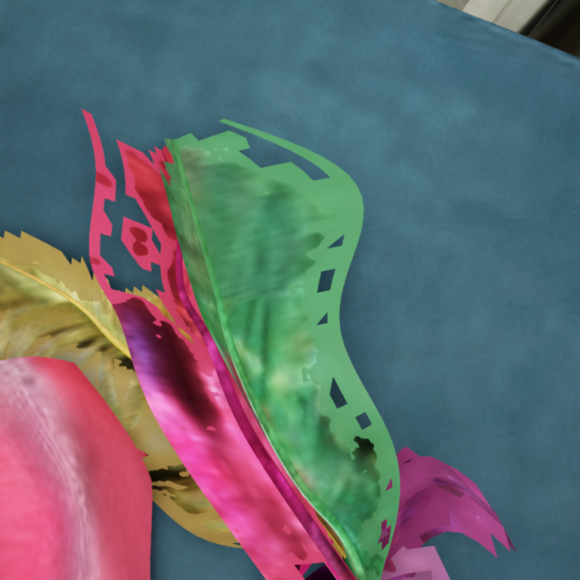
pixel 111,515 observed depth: 17 centimetres
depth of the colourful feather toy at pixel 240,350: 17 centimetres
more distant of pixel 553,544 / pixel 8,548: Pixel 553,544
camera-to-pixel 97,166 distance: 19 centimetres
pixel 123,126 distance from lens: 22 centimetres
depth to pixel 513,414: 23 centimetres
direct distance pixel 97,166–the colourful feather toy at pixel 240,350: 7 centimetres
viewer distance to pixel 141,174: 20 centimetres
